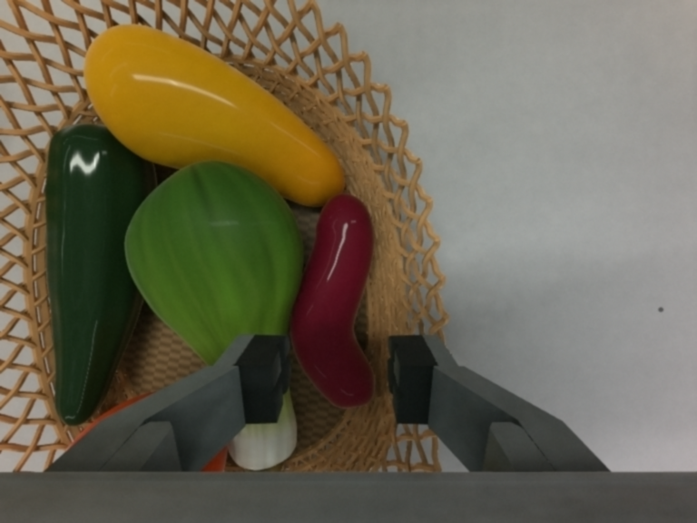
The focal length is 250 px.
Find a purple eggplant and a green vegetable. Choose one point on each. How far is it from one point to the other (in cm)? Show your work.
Purple eggplant: at (329, 316), depth ~ 13.0 cm
Green vegetable: at (240, 234), depth ~ 10.6 cm
Difference in the image plane ~ 5.4 cm
Depth difference = 13.0 - 10.6 = 2.4 cm
Straight-line distance = sqrt(difference in the image plane**2 + depth difference**2) = sqrt(5.4**2 + 2.4**2) = 5.9 cm
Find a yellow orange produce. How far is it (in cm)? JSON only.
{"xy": [207, 113], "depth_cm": 11.5}
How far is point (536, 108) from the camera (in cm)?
16.7
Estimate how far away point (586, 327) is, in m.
0.171
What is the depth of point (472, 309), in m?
0.171
